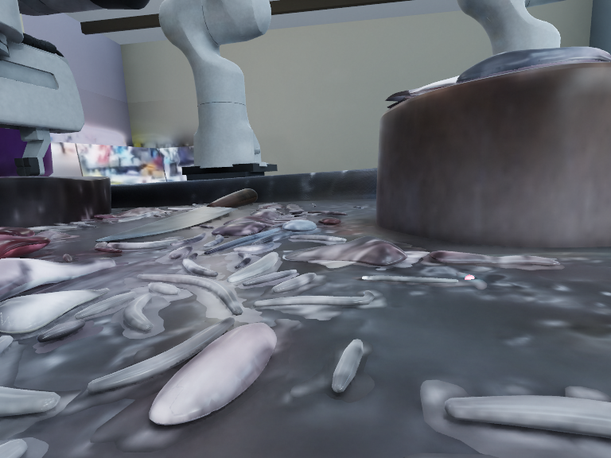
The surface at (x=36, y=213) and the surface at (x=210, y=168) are 40.4 centimetres apart.
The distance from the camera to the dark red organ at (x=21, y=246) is 23.2 centimetres.
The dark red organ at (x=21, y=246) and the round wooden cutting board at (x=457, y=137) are 29.7 centimetres apart.
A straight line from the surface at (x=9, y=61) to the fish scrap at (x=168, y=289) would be 31.6 centimetres long.
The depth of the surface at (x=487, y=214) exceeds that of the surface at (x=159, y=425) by 14.4 centimetres.
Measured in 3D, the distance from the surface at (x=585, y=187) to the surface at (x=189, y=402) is 22.8 centimetres.
